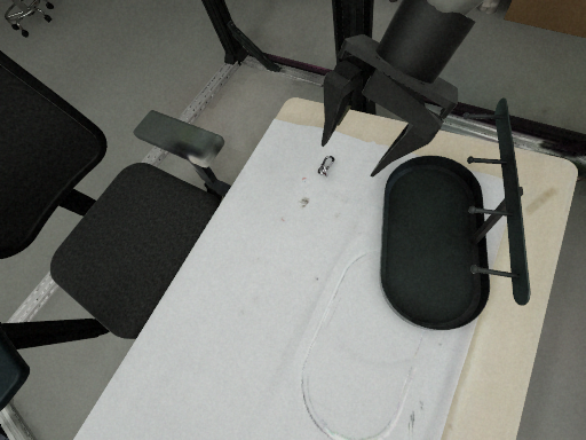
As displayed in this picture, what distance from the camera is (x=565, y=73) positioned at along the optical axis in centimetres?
125.3

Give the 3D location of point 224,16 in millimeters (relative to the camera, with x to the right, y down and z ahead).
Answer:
(-367, -1096, 1504)

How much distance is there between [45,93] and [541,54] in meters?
1.969

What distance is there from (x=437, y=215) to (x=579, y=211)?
96.4cm

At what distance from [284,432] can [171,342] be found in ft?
0.804

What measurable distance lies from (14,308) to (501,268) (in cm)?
199.1

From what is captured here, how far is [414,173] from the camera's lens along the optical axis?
527 mm

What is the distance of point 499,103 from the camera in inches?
13.68

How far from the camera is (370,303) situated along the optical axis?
18.04 inches

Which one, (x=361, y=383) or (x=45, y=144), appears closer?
(x=361, y=383)

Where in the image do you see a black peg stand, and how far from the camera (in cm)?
(438, 293), 43.9 cm

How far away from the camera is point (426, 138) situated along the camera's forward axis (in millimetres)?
230

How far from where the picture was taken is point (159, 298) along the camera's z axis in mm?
764

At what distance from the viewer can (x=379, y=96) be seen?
23.0 centimetres

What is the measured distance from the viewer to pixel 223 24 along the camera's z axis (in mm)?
1519

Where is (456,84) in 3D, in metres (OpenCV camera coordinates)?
(0.793, -0.659, 1.354)

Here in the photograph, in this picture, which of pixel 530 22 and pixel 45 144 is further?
pixel 530 22
